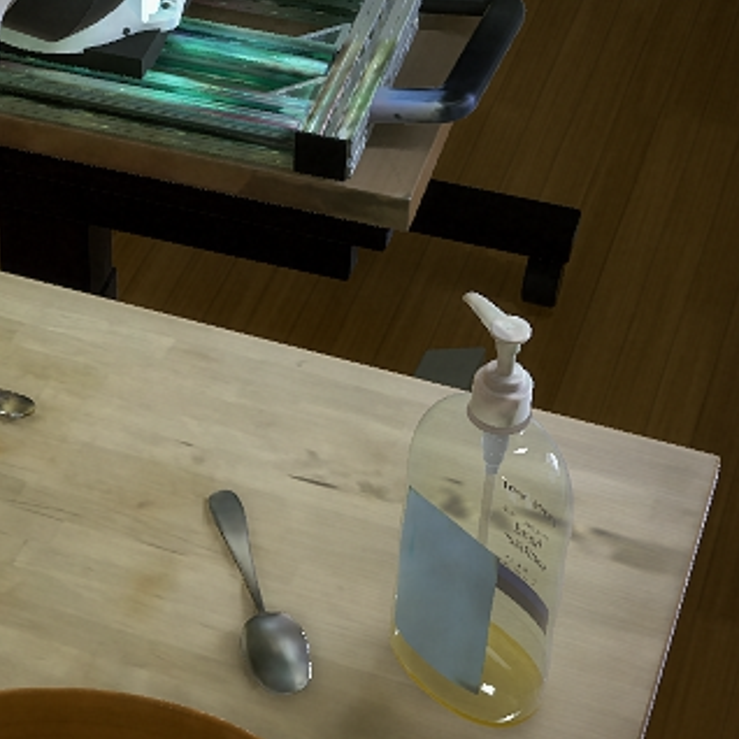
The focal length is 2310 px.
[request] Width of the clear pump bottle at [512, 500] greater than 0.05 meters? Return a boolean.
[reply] True
